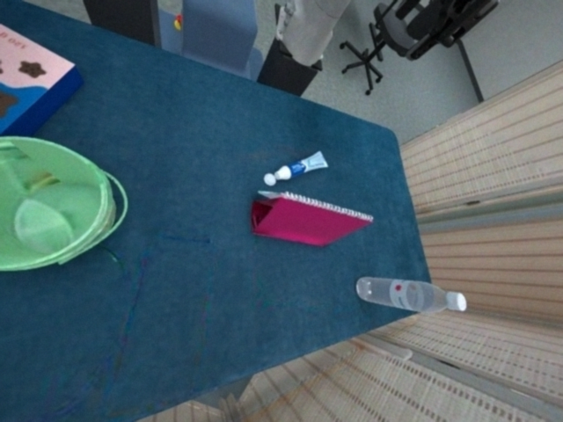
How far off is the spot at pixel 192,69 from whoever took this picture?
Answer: 18 in
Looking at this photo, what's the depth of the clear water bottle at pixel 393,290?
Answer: 17 in
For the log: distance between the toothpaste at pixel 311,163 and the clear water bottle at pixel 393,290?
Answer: 15 in
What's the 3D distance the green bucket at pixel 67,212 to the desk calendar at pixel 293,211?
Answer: 14 in
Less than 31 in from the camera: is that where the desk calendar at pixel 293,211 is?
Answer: yes
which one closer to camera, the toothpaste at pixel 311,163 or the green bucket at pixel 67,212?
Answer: the green bucket
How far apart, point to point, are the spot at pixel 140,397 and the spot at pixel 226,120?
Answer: 22 in
